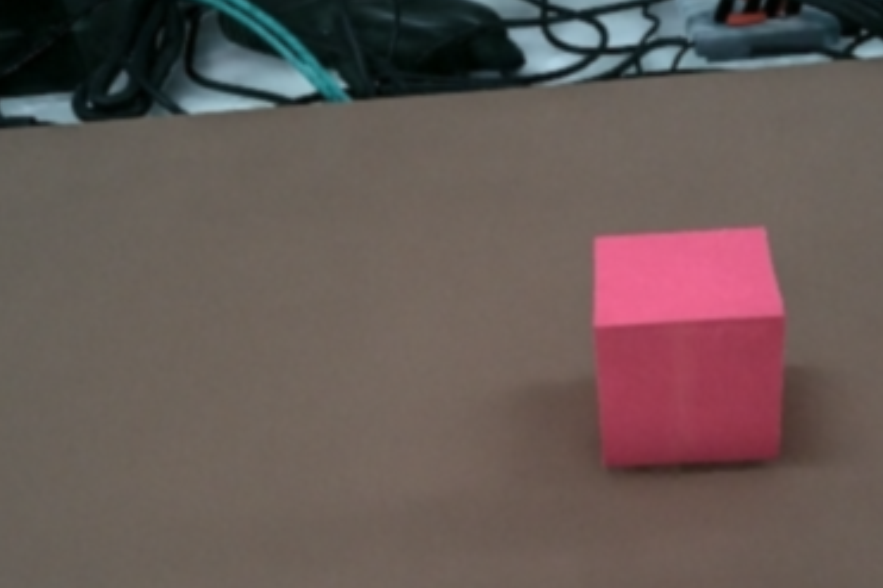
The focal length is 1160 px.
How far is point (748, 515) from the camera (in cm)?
38.5
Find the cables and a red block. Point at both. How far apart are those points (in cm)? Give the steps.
Cables: at (193, 5), depth ~ 86.0 cm
Red block: at (662, 324), depth ~ 37.3 cm
Gap in the image plane ~ 41.7 cm
Depth gap = 86.0 - 37.3 = 48.7 cm
Total distance = sqrt(gap in the image plane**2 + depth gap**2) = sqrt(41.7**2 + 48.7**2) = 64.1 cm
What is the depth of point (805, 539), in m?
0.374
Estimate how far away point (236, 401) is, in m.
0.460
